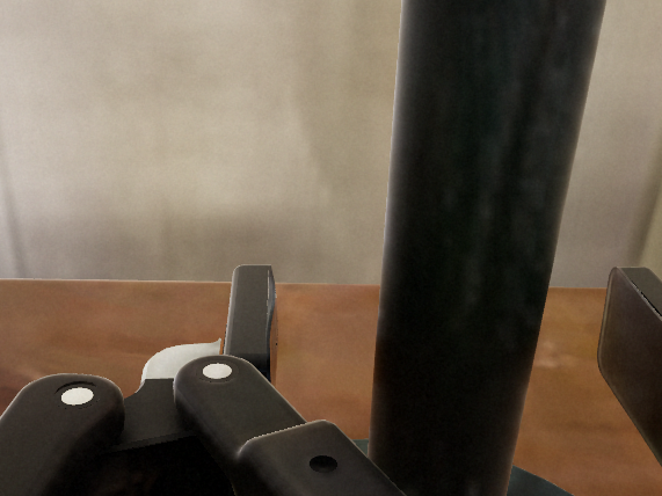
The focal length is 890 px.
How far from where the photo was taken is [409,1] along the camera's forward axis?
11.5cm

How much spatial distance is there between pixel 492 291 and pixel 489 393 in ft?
0.066

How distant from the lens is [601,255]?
0.550 metres

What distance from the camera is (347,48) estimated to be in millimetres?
448

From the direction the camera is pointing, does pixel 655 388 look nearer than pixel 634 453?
Yes

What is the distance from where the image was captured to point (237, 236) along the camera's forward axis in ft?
1.635

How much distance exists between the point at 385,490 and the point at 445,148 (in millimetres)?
48

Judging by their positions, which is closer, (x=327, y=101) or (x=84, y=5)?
(x=84, y=5)

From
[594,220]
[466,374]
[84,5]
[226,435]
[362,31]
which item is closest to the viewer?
[226,435]

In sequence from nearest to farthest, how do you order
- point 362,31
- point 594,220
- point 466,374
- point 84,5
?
point 466,374 → point 84,5 → point 362,31 → point 594,220

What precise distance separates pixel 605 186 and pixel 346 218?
0.151 meters

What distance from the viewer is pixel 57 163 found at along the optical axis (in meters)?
0.455

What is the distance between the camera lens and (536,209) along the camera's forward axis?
0.404 feet

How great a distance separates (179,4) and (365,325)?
181mm

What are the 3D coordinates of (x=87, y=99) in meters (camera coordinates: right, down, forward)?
(-0.123, -0.075, 0.439)

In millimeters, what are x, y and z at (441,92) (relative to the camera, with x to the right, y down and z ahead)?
(14, -20, 115)

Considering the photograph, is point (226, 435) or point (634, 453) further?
point (634, 453)

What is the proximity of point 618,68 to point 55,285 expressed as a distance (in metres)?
0.311

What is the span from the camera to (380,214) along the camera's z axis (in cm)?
50.7

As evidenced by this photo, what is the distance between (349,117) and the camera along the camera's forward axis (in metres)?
0.470

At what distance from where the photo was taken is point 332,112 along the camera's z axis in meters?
0.467

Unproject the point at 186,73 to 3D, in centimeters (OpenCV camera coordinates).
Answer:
(-7.3, -8.8, 44.1)
